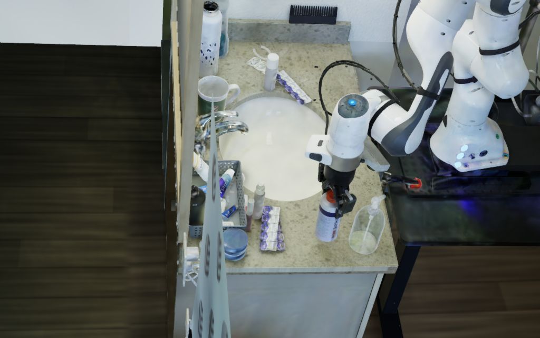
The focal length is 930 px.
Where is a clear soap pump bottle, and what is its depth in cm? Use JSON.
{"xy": [367, 229], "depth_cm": 234.4}
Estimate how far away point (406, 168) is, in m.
2.633
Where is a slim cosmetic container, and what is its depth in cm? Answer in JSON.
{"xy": [250, 207], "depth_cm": 235.8}
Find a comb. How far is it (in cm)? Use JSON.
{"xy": [294, 17], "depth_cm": 288.6}
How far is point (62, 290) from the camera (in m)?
3.250
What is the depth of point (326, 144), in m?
2.174
